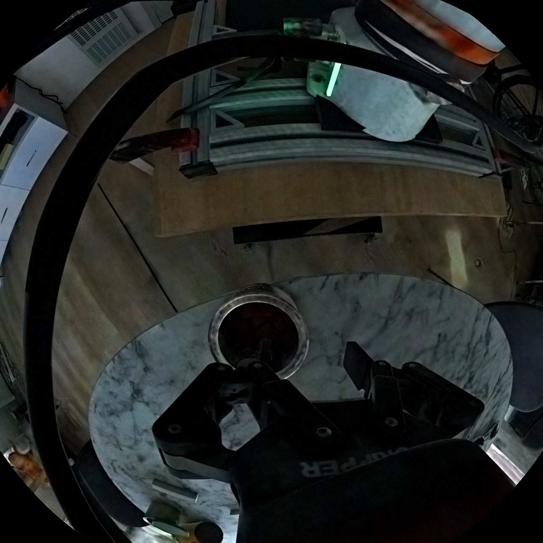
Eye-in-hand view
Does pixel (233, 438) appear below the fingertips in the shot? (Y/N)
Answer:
Y.
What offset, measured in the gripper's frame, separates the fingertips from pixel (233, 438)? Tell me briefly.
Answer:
80mm to the left, 187mm down and 79mm forward.
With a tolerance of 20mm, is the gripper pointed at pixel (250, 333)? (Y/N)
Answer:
N.
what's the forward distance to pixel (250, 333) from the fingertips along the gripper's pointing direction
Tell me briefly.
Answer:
72mm along the approach axis.
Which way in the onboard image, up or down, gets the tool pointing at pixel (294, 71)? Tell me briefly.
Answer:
Up, as the camera sees it.
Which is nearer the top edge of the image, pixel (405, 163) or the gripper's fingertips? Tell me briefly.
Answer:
Pixel (405, 163) is closer to the top edge than the gripper's fingertips.
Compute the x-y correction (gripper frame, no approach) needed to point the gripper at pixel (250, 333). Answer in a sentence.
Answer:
It's 49mm to the left and 14mm down.
